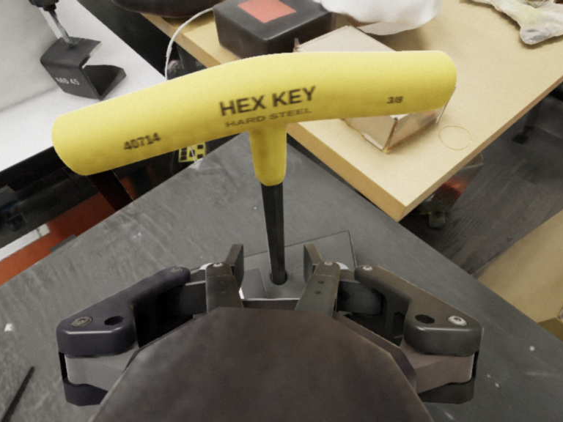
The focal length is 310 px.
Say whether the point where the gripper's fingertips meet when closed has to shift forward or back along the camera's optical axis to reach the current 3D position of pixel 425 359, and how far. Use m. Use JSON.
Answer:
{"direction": "back", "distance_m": 0.101}

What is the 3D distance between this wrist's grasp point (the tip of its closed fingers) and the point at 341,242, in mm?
71

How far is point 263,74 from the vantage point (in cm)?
8.8

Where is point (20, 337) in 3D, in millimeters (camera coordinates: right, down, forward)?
(-213, 103, 249)

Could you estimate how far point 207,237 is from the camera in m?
0.30

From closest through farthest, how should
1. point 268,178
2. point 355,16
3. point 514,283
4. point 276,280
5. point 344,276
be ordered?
1. point 268,178
2. point 344,276
3. point 276,280
4. point 355,16
5. point 514,283

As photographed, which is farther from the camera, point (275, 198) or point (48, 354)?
point (48, 354)

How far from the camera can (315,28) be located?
390mm

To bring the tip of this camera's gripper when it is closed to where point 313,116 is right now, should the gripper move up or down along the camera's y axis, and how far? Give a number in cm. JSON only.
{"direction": "up", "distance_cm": 6.0}

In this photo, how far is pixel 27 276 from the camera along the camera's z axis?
0.28m

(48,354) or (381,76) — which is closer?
(381,76)

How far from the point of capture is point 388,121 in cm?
29.9

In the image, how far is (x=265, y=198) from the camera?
0.14 metres

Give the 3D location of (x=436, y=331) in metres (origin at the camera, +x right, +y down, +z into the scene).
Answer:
(0.048, 0.037, 0.095)

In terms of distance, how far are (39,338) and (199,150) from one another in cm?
117.3

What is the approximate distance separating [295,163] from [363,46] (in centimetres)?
15.8

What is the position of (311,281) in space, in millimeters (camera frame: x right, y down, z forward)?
(12, 28, 121)

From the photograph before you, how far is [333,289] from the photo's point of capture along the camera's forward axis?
0.12 metres

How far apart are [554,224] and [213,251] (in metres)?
0.70

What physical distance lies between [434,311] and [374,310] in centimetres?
4.0

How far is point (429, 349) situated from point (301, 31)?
38.7 centimetres

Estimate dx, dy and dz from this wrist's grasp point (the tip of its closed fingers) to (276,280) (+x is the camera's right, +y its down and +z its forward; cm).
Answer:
(0.2, 2.1, 2.7)

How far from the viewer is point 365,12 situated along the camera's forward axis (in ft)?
1.23

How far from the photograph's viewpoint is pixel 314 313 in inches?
2.43

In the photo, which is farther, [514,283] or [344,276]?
[514,283]

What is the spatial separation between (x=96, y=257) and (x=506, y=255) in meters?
0.88

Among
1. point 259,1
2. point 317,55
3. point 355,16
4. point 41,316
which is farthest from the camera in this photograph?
point 259,1
